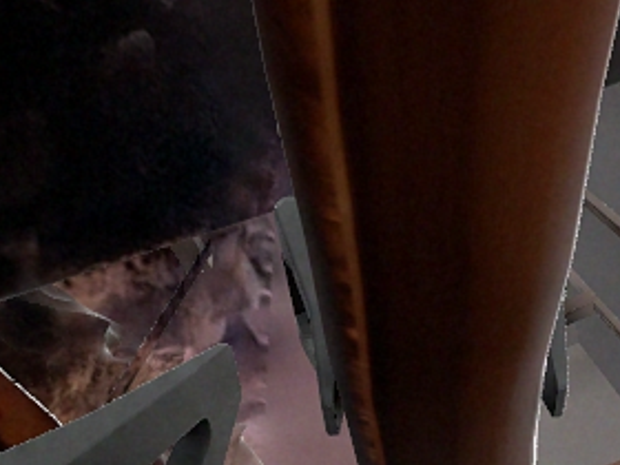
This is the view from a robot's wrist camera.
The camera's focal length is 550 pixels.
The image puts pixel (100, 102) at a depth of 142cm.
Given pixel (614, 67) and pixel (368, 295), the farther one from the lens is pixel (614, 67).
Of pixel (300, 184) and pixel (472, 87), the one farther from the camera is pixel (300, 184).
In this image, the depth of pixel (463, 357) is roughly 12cm.
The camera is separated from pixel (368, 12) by 8cm.
